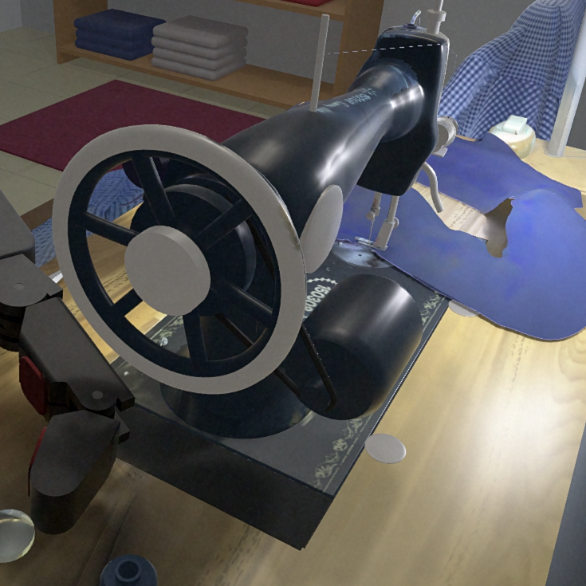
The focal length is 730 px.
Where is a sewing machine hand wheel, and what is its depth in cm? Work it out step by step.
Position in the image: (212, 238)
Opposite edges: (86, 143), (275, 369)
Size in the image = √((275 − 86)² + (369 − 143)²) = 295 px
Actual size ≈ 13.5 cm
Distance = focal length × actual size ÷ size in the image = 730 × 13.5 ÷ 295 = 33.4 cm
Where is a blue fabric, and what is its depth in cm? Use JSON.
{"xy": [540, 293], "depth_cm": 60.8}
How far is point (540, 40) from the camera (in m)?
1.074
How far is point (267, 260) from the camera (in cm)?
35.7
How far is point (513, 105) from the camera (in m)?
1.127
